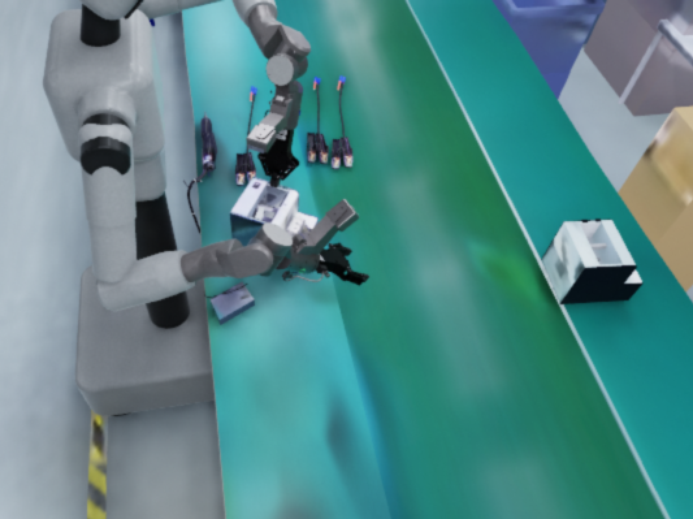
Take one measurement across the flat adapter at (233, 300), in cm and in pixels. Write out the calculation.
True span ≈ 9.2 cm
Edge pixels: (214, 312), (249, 292)
Span in the image = sqrt((249 - 214)^2 + (312 - 292)^2) = 40 px
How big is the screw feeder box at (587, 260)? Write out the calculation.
True span ≈ 20.9 cm
Edge pixels: (571, 221), (604, 301)
Span in the image = sqrt((604 - 571)^2 + (301 - 221)^2) = 87 px
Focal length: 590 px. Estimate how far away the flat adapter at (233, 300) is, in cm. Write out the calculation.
Distance = focal length * true span / span in the image = 590 * 9.2 / 40 = 135.7 cm
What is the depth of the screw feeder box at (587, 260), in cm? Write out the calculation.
Distance = focal length * true span / span in the image = 590 * 20.9 / 87 = 141.7 cm
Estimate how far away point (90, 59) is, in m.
1.079
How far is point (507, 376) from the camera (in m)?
1.281
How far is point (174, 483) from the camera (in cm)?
183.3
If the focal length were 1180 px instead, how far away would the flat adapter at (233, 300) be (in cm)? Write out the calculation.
Distance = focal length * true span / span in the image = 1180 * 9.2 / 40 = 271.4 cm
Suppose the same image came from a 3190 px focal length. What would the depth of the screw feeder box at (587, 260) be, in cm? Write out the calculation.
Distance = focal length * true span / span in the image = 3190 * 20.9 / 87 = 766.3 cm
